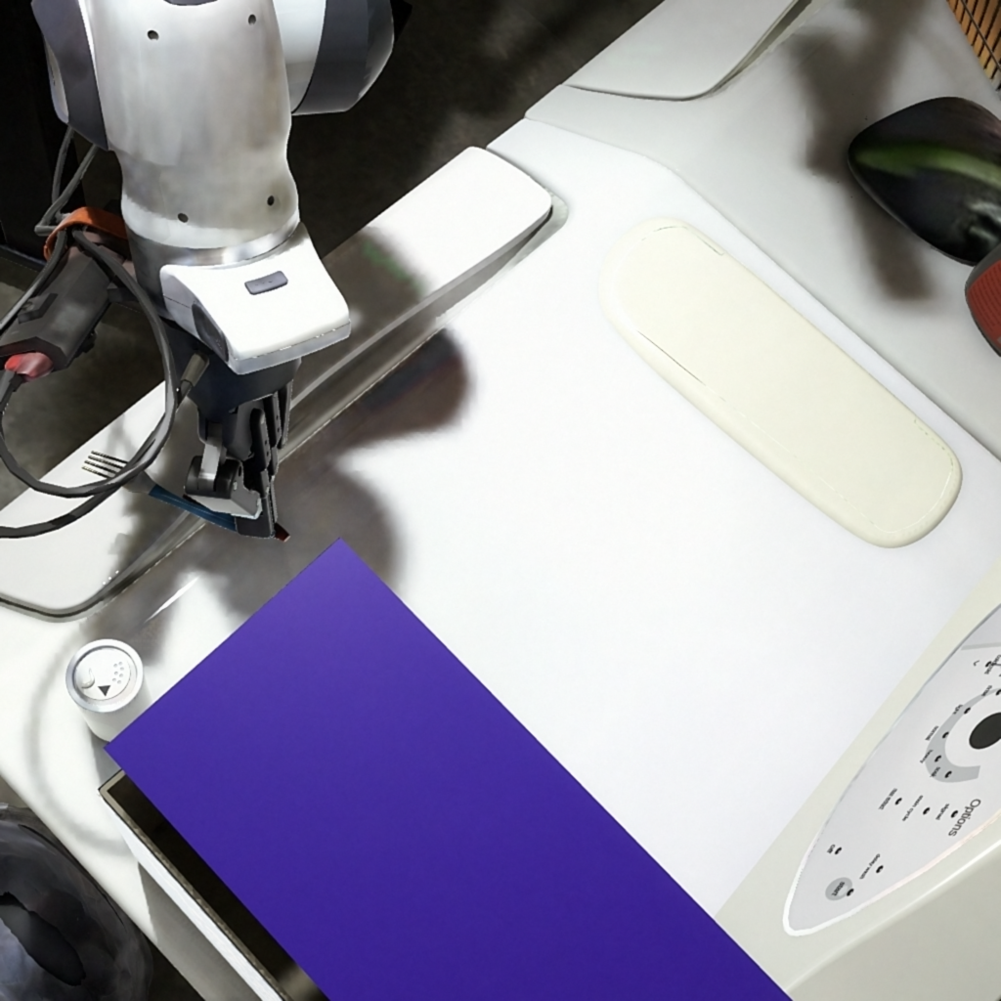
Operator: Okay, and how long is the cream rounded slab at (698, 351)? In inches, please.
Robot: I'd put the cream rounded slab at (698, 351) at 12.9 in.
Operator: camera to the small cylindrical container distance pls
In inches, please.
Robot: 27.4 in.
